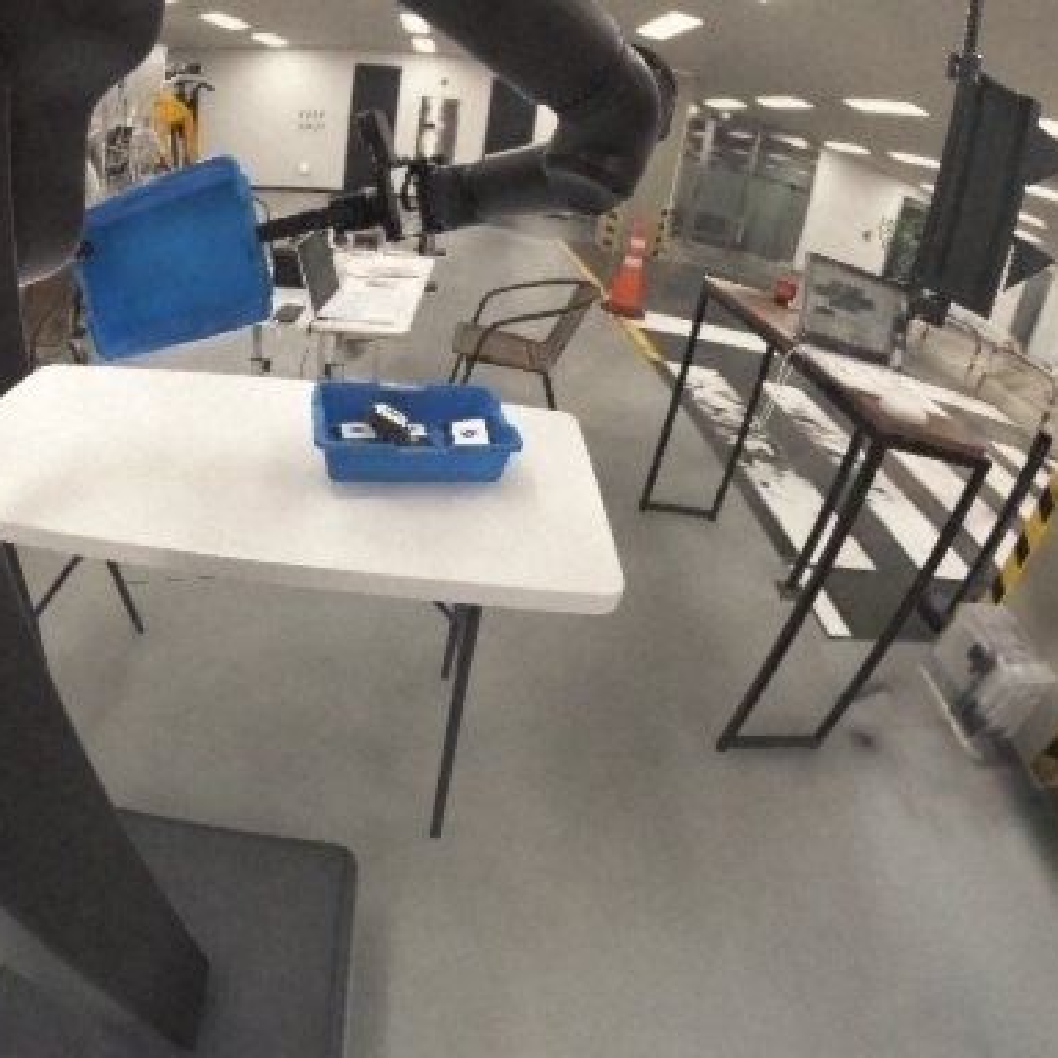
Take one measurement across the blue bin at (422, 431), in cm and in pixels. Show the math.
Real size ≈ 31.5 cm
Opposite edges: (314, 431), (517, 431)
Size in the image = 517 − 314 = 203 px
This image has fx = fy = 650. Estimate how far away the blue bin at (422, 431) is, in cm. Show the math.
Distance from the camera = focal length × real size ÷ size in the image = 650 × 31.5 ÷ 203 = 100.9 cm
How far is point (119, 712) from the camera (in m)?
1.42
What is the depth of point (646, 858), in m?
1.29
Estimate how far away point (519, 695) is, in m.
1.66
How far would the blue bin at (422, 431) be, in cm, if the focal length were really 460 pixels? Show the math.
Distance from the camera = focal length × real size ÷ size in the image = 460 × 31.5 ÷ 203 = 71.4 cm
